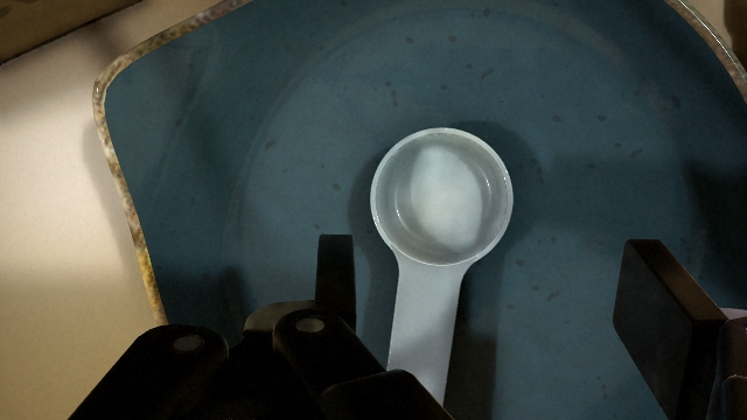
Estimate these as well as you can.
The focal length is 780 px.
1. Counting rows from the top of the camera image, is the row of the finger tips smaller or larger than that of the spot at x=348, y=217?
larger
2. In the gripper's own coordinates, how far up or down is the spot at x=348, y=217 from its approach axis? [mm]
19 mm down
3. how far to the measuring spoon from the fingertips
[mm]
72 mm
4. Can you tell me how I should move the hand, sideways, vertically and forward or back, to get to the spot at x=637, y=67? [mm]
55 mm right / 31 mm up / 72 mm forward
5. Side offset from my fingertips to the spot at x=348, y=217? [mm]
31 mm left
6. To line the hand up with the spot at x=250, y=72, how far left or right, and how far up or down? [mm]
60 mm left / 28 mm up
